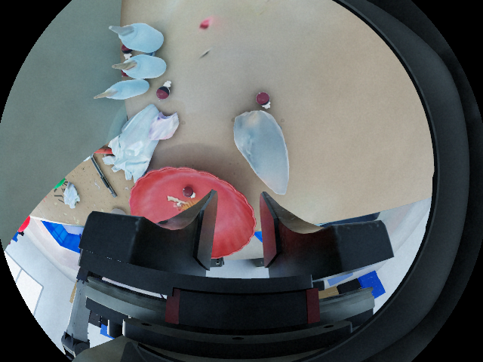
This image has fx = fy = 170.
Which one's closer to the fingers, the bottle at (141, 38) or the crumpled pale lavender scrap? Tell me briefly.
Looks like the crumpled pale lavender scrap.

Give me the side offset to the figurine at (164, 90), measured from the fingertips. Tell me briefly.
Roughly 10.8 centimetres to the left for the figurine at (164, 90).

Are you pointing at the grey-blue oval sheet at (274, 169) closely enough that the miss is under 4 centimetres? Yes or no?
no

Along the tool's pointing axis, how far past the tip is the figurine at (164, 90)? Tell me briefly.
The figurine at (164, 90): 14.2 centimetres.

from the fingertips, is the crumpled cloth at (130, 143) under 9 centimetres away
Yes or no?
no

